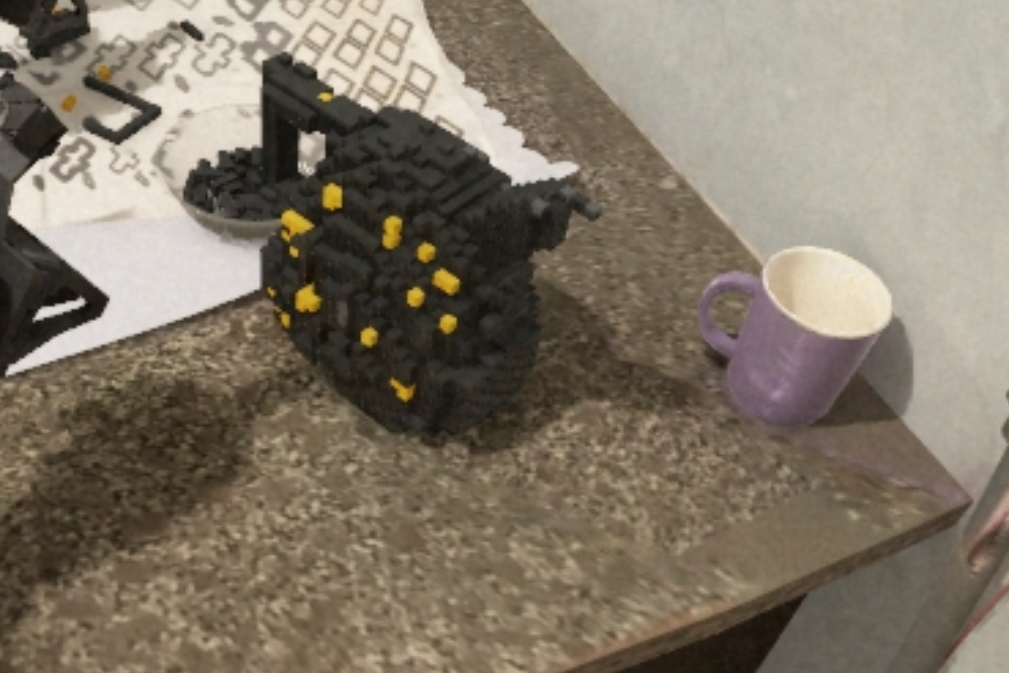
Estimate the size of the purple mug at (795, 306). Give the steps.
Actual size ≈ 12.3 cm
Opposite edges: (734, 396), (834, 251)
Size in the image = √((834 − 734)² + (396 − 251)²) = 176 px
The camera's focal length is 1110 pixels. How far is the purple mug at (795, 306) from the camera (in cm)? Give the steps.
Depth = focal length × actual size / size in the image = 1110 × 12.3 / 176 = 77.6 cm
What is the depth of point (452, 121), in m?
1.00
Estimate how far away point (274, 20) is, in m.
1.09
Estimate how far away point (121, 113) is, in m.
0.95
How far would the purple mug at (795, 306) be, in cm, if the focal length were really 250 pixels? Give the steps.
Depth = focal length × actual size / size in the image = 250 × 12.3 / 176 = 17.5 cm
